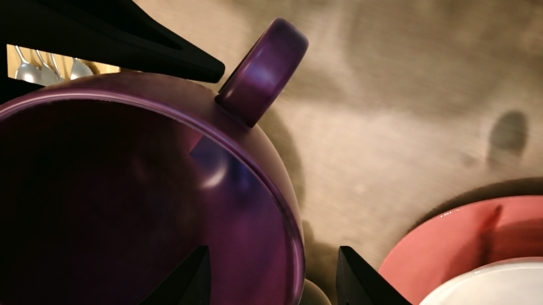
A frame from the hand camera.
Q1. Relative to where the hand is now, is pixel [513, 79] left or right?
A1. right

Q2. Determine the axial distance between the fingertips and pixel [124, 48]. I need it in centimeters. Just the number.
A2. 3.2

Q3. Tell me whether pixel [27, 193] sits left of the fingers. True or false?
A3. true

Q4. How much distance separates the camera from pixel [513, 79] (centimeters)? Just the number.
A4. 23.1

Q5. right shift needed to reach pixel [124, 48]? True or false?
A5. false

Q6. How far does the hand need to go straight ahead to be even with pixel [27, 193] (centimeters)? Just the number.
A6. 2.7

Q7. In the gripper's frame of reference, is pixel [27, 193] up or down from the jaws' axis, and how much (centimeters)? Just the number. Positive means down.
A7. -0.6

